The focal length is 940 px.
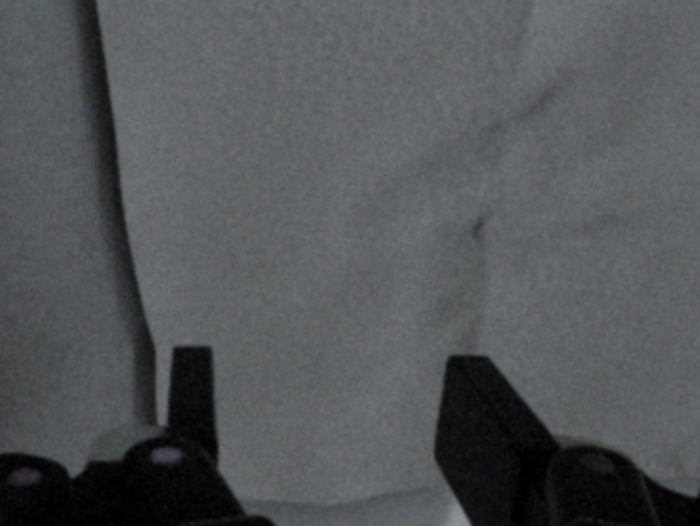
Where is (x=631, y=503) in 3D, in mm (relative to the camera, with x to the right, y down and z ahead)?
(35, 30, 122)

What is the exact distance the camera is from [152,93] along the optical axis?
24.9 cm

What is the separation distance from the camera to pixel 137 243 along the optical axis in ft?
0.85

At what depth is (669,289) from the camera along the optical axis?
0.997 ft

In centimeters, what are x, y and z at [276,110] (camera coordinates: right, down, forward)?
(-2.1, -4.1, 25.9)

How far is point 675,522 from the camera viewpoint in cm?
13.0

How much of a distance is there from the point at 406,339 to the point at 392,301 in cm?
1.4

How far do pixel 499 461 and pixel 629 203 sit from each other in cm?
16.3

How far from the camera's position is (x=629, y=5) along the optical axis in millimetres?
272

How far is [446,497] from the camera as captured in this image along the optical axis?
0.32 m

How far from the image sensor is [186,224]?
0.26 metres

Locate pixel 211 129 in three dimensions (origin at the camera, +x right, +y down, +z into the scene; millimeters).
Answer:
(-38, -36, 257)

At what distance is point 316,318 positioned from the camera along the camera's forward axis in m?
0.28

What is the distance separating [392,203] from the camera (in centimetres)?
27.4
